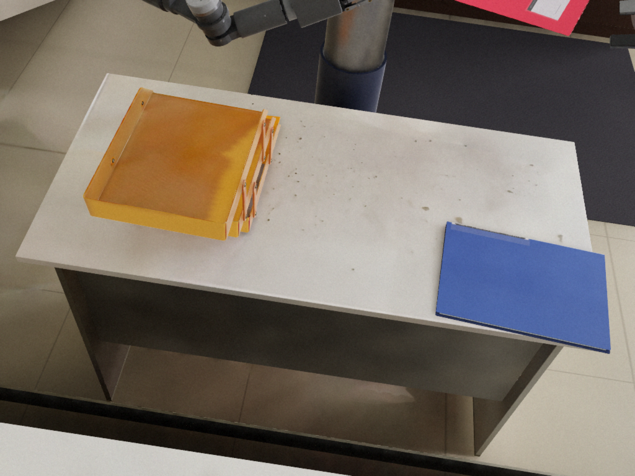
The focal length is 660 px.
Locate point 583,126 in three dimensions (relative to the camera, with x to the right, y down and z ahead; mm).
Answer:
(1144, -479, 2847)

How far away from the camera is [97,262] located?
1.343 m

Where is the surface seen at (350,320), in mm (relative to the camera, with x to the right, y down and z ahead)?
(75, 188, 1504)

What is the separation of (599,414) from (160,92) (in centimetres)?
159.4

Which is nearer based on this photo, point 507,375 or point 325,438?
point 507,375

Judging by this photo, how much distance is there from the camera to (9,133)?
2549mm

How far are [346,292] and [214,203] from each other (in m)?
0.329

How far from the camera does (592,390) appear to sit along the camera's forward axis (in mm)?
2071

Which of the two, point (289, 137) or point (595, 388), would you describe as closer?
point (289, 137)

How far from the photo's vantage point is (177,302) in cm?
153.5

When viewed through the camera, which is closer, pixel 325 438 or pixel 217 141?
pixel 217 141

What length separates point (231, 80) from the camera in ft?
9.365

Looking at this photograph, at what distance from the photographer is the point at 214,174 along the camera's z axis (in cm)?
126.8

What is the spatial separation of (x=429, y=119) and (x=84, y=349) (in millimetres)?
1647

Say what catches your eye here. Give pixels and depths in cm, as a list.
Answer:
- blue folder [529, 282]: 139.1 cm

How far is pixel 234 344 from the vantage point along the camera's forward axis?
1659 millimetres

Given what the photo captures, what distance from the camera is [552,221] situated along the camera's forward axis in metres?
1.516

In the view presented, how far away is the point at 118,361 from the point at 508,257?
115.6 cm
